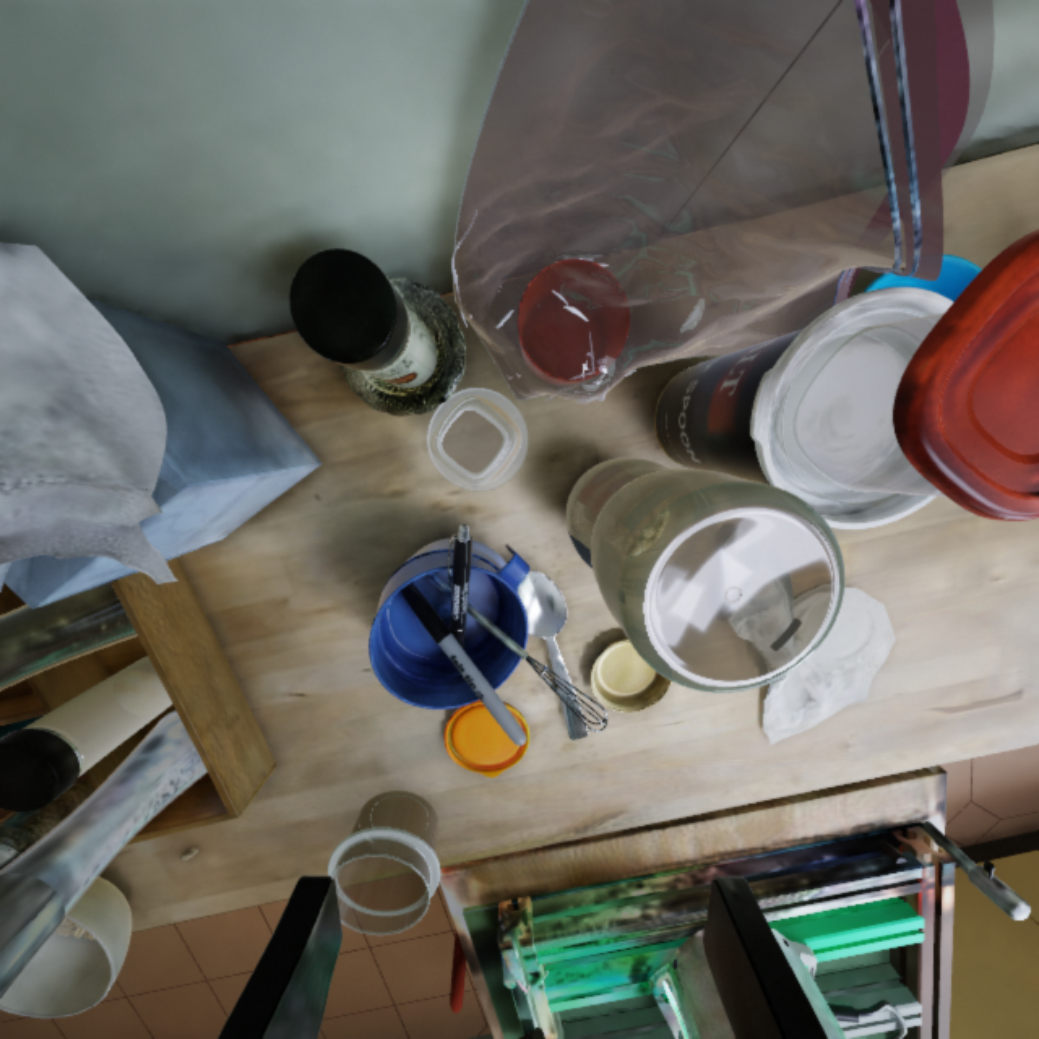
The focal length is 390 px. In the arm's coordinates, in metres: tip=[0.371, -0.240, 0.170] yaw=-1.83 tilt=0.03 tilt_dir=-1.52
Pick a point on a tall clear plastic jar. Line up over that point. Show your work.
Tall clear plastic jar: pixel (758, 554)
Where the gripper would land: (514, 593)
Offset right in the image ≈ 0.084 m
Offset up in the image ≈ 0.065 m
Image right, in the arm's axes = (cos(yaw), sin(yaw)) = (cos(-1.83), sin(-1.83)) = (-0.256, -0.967)
Image up, in the arm's axes = (-sin(yaw), cos(yaw)) = (0.967, -0.256)
Move = offset right × image right + offset up × image up = 0.084 × (-0.256, -0.967) + 0.065 × (0.967, -0.256) = (0.041, -0.098) m
New position = tip + move = (0.371, -0.240) + (0.041, -0.098) = (0.412, -0.338) m
Length of the move = √(0.041² + (-0.098)²) = 0.106 m
Lined up to begin with (within 0.02 m)? 0.106 ≥ 0.02, so no
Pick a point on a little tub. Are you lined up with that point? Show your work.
Little tub: pixel (476, 434)
Where the gripper would land: (514, 593)
Offset right in the image ≈ -0.024 m
Offset up in the image ≈ 0.106 m
Image right, in the arm's axes = (cos(yaw), sin(yaw)) = (cos(-1.83), sin(-1.83)) = (-0.256, -0.967)
Image up, in the arm's axes = (-sin(yaw), cos(yaw)) = (0.967, -0.256)
Move = offset right × image right + offset up × image up = -0.024 × (-0.256, -0.967) + 0.106 × (0.967, -0.256) = (0.109, -0.004) m
New position = tip + move = (0.371, -0.240) + (0.109, -0.004) = (0.480, -0.244) m
Length of the move = √(0.109² + (-0.004)²) = 0.109 m
Lined up (within 0.02 m)? 0.109 ≥ 0.02, so no
